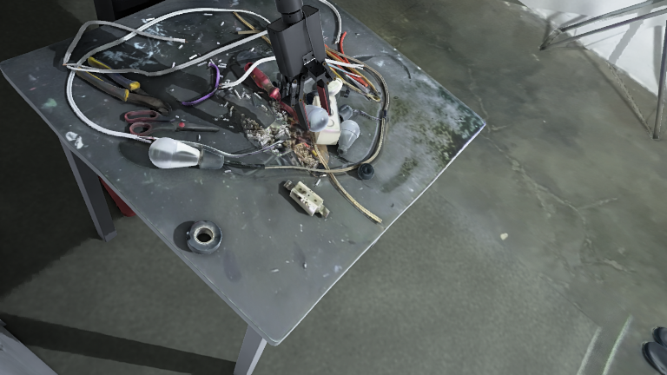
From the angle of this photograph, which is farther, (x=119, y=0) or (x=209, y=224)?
(x=119, y=0)

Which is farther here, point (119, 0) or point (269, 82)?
point (119, 0)

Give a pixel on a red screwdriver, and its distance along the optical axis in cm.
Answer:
[272, 92], 112.1 cm

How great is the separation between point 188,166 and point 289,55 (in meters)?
0.314

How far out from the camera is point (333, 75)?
0.960m

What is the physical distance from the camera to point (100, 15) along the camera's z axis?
4.351ft

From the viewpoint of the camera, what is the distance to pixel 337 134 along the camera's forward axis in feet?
3.546

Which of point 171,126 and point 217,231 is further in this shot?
point 171,126

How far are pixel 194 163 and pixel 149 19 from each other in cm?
44.0

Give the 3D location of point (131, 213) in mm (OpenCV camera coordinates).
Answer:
(-713, 94, 1703)

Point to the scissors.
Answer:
(162, 120)

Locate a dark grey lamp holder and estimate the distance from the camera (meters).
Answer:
[210,161], 0.978 meters

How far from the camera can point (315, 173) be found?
1062 mm

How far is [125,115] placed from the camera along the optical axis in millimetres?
1008

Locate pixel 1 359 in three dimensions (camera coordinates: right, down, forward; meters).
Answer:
(-0.731, 0.379, 1.061)

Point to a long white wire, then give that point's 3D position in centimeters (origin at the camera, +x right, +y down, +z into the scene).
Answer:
[85, 119], at (-50.2, -13.8, 97.7)

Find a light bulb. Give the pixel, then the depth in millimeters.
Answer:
(318, 115), 983 millimeters

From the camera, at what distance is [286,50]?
0.848 m

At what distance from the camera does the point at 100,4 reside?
4.206ft

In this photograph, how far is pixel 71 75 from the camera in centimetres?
102.1

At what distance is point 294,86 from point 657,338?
1.932m

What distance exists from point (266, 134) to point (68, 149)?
1.717 ft
